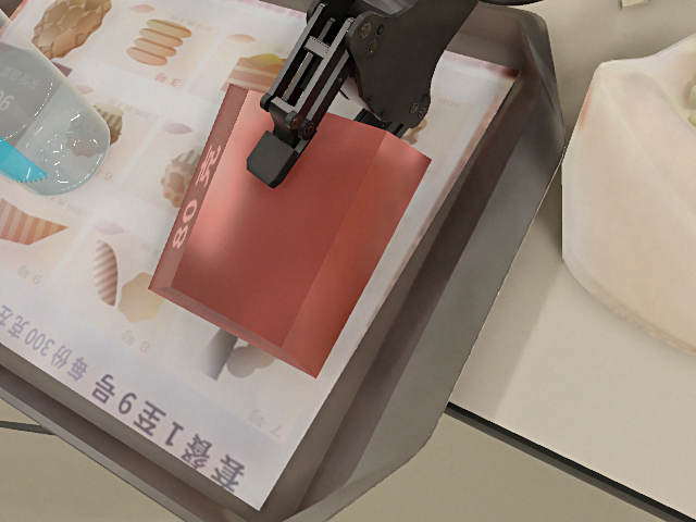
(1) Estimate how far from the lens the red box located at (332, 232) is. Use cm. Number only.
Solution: 26.1
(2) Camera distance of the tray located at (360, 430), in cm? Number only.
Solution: 27.8
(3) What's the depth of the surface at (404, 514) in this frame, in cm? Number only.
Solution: 56.3
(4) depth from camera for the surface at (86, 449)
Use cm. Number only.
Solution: 29.8
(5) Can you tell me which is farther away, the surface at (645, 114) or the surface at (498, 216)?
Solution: surface at (498, 216)
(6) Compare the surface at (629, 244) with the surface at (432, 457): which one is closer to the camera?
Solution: surface at (629, 244)
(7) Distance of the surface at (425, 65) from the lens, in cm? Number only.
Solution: 29.7
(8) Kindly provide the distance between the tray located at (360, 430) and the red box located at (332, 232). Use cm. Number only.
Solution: 8.7
